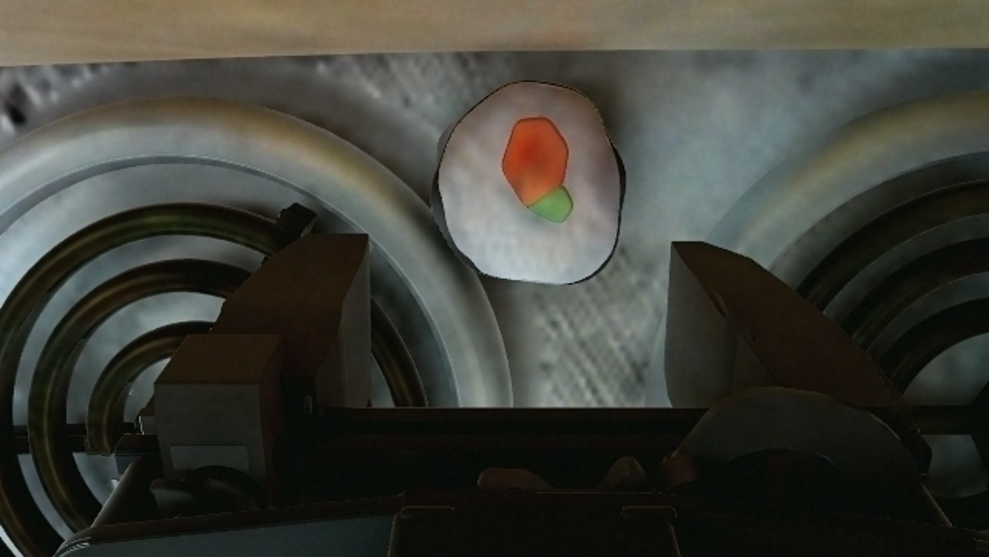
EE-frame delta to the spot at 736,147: right by 5cm, up by 2cm and forward by 4cm
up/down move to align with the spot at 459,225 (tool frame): up by 1cm
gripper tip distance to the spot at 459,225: 2cm
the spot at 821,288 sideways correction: right by 6cm
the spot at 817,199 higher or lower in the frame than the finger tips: higher
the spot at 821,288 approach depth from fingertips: 2cm
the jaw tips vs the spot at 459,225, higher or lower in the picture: lower
